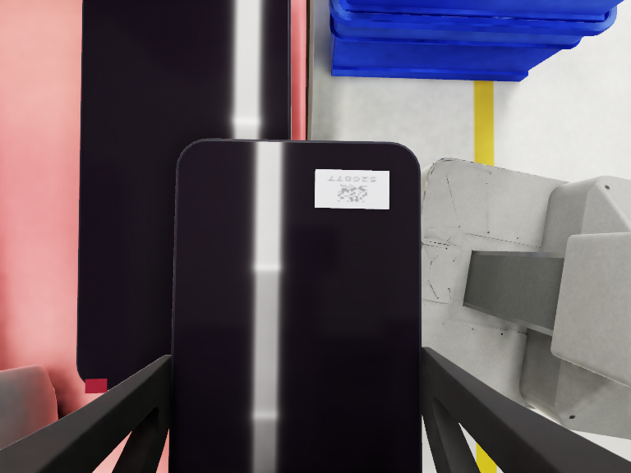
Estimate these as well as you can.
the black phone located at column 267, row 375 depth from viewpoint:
10.4 cm
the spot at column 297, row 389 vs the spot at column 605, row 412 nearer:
the spot at column 297, row 389
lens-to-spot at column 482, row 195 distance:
75.2 cm
